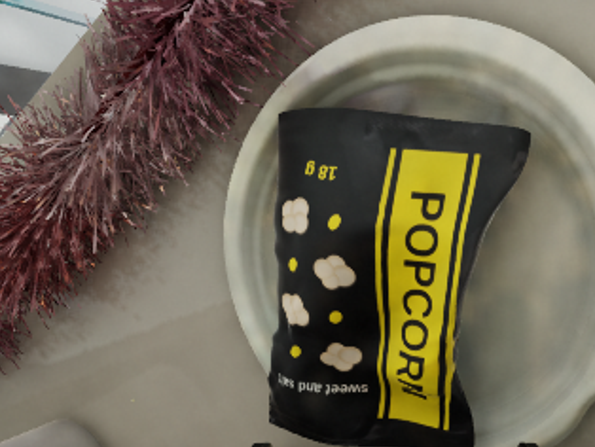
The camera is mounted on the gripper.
Prompt: Please report the distance between the lens and the surface at x=588, y=366.
Response: 206 mm

Prompt: Depth of the surface at x=345, y=389 from the viewer?
Response: 242 mm

Prompt: Is the distance from the camera to the surface at x=251, y=283 greater than the distance to the surface at x=461, y=375? (Y/N)
Response: Y

Prompt: depth from camera for the surface at x=389, y=372
Response: 229 mm

Prompt: what is distance of the surface at x=497, y=107 to the camera
Response: 235 mm

Prompt: Let me know the depth of the surface at x=520, y=294.
Response: 237 mm

Prompt: The surface at x=588, y=366 from the surface at x=520, y=294, distance?
Response: 48 mm

